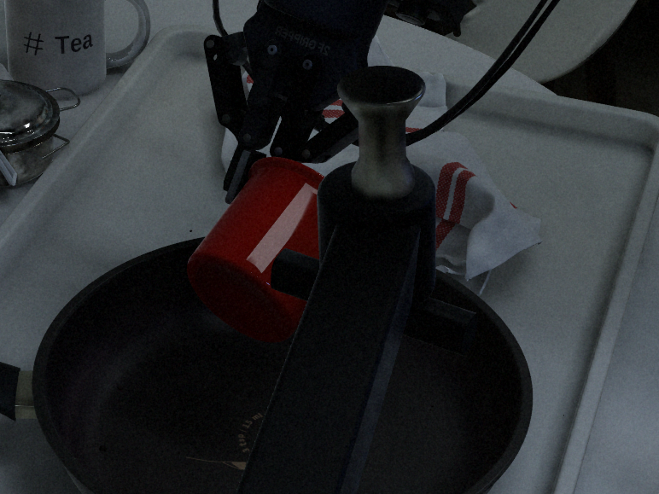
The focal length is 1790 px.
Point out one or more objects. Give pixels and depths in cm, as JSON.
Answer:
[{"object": "round metal cookware", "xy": [24, 143], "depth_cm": 137.3}]

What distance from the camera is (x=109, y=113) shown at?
1.433m

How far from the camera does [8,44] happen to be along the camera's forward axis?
4.903 feet

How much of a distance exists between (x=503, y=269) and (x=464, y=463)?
0.746 feet

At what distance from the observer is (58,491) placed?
43.60 inches

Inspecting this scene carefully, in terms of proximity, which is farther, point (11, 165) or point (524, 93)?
point (524, 93)

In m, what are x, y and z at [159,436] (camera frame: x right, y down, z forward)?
(-0.109, 0.121, 1.148)

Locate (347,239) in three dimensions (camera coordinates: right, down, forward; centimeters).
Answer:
(0.4, -0.2, 41.2)

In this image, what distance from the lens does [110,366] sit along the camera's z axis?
1.195 meters

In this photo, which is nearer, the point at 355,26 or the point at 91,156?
the point at 355,26

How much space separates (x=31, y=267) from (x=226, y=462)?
25.4 centimetres

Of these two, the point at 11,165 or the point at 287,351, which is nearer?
the point at 287,351

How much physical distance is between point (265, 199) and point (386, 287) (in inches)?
27.25

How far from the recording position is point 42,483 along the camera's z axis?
1.113m

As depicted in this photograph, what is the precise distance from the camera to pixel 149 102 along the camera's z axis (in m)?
1.494

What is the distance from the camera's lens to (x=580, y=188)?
1424 millimetres

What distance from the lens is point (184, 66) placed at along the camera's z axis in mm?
1547

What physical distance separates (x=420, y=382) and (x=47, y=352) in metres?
0.252
